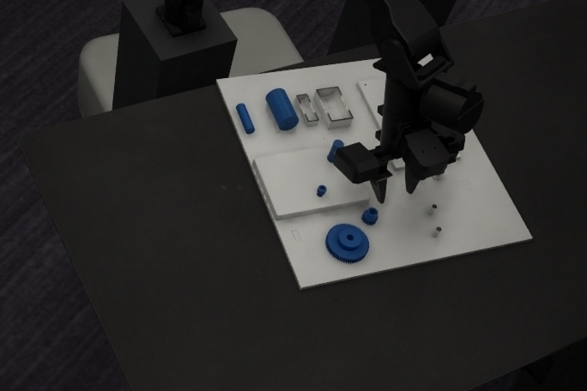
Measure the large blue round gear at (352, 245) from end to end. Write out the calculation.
Real size ≈ 6.2 cm
Opposite edges: (327, 234), (367, 252)
Size in the image = √((367 - 327)² + (252 - 234)²) = 44 px
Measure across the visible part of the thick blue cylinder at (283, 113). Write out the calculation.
Real size ≈ 6.6 cm
Opposite edges: (272, 90), (291, 128)
Size in the image = √((291 - 272)² + (128 - 90)²) = 42 px
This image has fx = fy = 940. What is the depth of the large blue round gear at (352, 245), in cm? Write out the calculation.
Depth = focal length × real size / size in the image = 940 × 6.2 / 44 = 132.5 cm
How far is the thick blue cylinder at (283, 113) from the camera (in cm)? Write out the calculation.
Depth = focal length × real size / size in the image = 940 × 6.6 / 42 = 147.7 cm
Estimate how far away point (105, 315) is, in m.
1.221
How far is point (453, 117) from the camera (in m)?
1.187
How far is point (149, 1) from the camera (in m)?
1.545
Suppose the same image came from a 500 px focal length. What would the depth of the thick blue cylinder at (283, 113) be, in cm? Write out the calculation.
Depth = focal length × real size / size in the image = 500 × 6.6 / 42 = 78.6 cm
